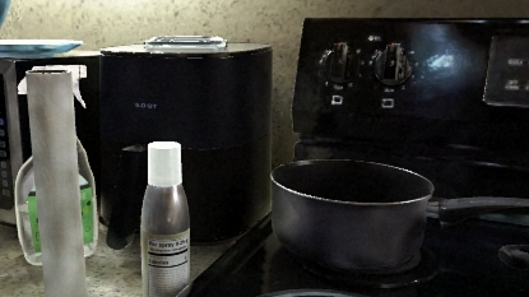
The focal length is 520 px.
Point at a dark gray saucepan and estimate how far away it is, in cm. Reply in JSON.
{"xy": [379, 233], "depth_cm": 56.1}
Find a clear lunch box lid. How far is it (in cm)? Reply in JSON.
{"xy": [200, 43], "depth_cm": 77.8}
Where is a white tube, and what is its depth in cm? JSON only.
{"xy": [63, 159], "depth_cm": 56.2}
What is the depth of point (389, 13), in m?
0.846
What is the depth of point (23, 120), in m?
0.772
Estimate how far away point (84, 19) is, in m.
1.114
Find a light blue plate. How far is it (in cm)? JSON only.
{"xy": [41, 46], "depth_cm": 76.9}
